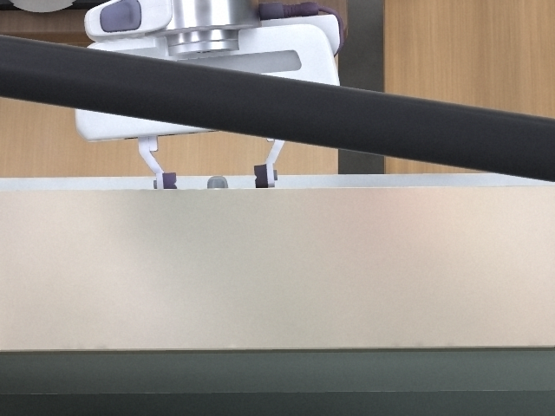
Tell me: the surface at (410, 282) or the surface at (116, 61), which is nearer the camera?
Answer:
The surface at (116, 61) is nearer.
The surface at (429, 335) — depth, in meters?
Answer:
I'd estimate 1.16 meters.
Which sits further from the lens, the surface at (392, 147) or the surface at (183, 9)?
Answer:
The surface at (183, 9), by depth.
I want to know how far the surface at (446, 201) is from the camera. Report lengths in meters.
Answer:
The camera is 1.19 meters from the surface at (446, 201).
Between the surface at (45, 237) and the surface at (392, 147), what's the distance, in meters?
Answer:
It comes to 0.64 meters.
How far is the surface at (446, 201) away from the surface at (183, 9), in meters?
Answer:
That's roughly 0.24 meters.
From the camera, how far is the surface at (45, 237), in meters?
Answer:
Roughly 1.18 meters.
